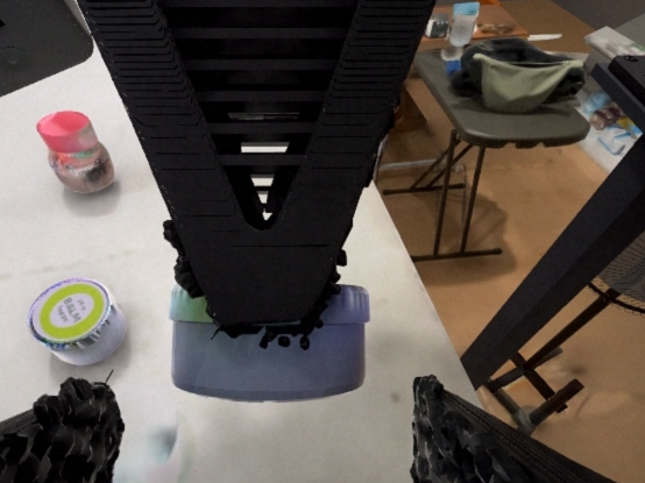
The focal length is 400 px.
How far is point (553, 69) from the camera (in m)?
1.256
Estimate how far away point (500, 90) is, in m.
1.288
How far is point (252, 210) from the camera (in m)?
0.064
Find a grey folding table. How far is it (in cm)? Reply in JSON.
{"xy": [484, 120], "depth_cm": 132.0}
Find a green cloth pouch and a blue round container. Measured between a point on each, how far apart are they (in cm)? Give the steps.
Green cloth pouch: pixel (501, 91), depth ≈ 128.9 cm
Blue round container: pixel (245, 376), depth ≈ 6.2 cm
Gap in the image plane ≈ 88.1 cm
Depth gap = 128.9 - 6.2 = 122.7 cm
Distance = sqrt(gap in the image plane^2 + depth gap^2) = sqrt(88.1^2 + 122.7^2) = 151.1 cm
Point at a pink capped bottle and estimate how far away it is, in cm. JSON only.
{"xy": [96, 161], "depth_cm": 27.4}
